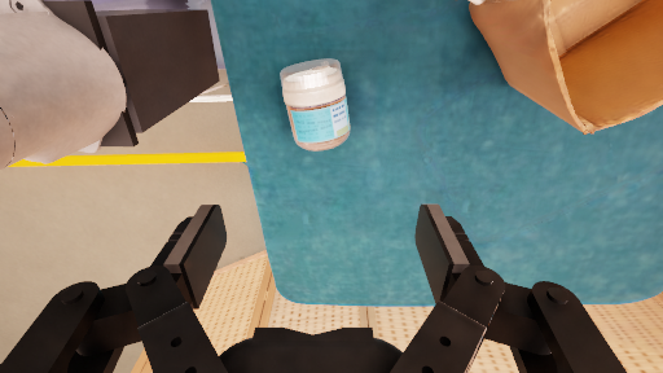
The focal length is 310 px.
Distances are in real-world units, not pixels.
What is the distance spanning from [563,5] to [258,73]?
34.7 centimetres

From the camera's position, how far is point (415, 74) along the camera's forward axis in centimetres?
38.0

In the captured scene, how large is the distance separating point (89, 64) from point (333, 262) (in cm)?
42.6

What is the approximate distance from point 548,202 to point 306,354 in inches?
20.27

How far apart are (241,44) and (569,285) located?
65.7 centimetres

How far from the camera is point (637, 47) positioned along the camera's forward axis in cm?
29.6

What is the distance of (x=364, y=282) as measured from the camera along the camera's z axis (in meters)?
0.56

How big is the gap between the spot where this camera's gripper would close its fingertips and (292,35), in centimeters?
28.9

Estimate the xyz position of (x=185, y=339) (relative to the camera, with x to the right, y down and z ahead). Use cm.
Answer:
(-3.4, 3.5, 7.2)

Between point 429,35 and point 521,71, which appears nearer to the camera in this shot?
point 521,71

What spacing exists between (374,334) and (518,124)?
0.79 meters

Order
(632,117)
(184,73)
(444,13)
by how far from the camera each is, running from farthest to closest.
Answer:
(184,73) > (444,13) > (632,117)

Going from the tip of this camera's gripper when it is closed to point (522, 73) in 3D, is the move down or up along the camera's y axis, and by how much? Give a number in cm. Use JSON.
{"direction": "up", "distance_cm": 12.2}

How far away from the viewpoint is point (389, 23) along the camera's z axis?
35.3 cm

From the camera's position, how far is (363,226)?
0.50 m

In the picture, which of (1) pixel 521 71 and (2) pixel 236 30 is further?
(2) pixel 236 30

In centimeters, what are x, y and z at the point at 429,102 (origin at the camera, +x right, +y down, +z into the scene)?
(12.4, -10.6, 39.7)

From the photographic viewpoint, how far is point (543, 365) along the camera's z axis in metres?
0.09

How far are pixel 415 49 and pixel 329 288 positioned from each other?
0.41 m

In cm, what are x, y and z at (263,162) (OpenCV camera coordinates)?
(-9.6, -3.4, 44.4)

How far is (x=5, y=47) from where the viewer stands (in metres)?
0.29

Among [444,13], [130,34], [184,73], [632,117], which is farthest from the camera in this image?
[184,73]

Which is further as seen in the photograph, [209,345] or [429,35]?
[429,35]

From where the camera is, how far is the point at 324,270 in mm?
549

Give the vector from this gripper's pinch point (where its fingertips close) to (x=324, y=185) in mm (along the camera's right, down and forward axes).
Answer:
(-6, -13, 318)

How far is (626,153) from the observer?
0.43 metres

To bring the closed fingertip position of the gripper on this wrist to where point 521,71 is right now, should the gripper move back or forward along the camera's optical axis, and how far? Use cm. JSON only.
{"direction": "forward", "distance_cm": 16.3}
